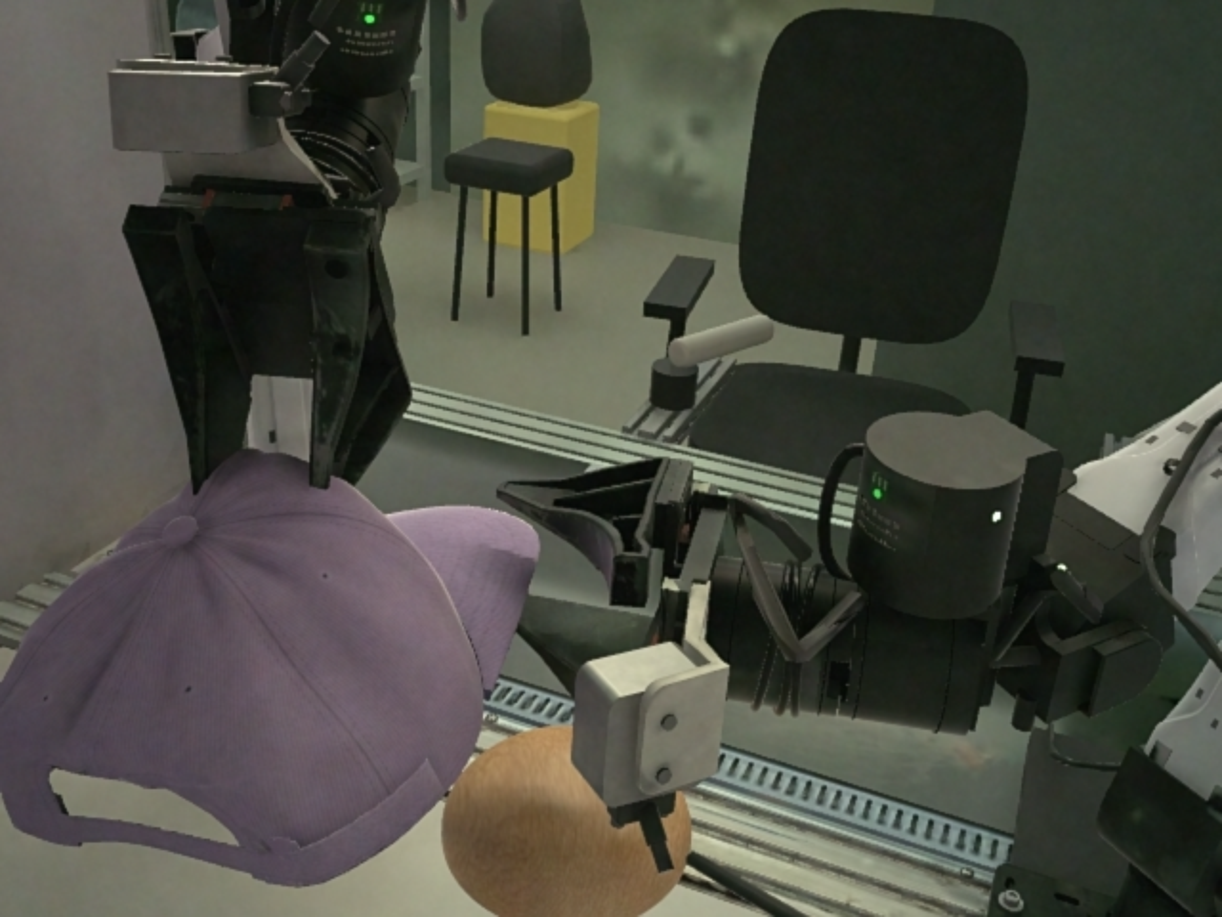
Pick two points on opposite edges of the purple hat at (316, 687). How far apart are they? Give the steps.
Actual size ≈ 16.7 cm
Edges: (40, 613), (481, 732)
Size in the image = sqrt((481 - 40)^2 + (732 - 613)^2) = 457 px
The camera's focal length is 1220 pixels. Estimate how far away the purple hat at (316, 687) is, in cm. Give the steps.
Distance = focal length * actual size / size in the image = 1220 * 16.7 / 457 = 44.6 cm
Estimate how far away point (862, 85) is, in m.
2.097
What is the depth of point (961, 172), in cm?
210.0
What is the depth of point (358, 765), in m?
0.399
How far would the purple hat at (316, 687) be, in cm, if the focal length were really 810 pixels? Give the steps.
Distance = focal length * actual size / size in the image = 810 * 16.7 / 457 = 29.6 cm
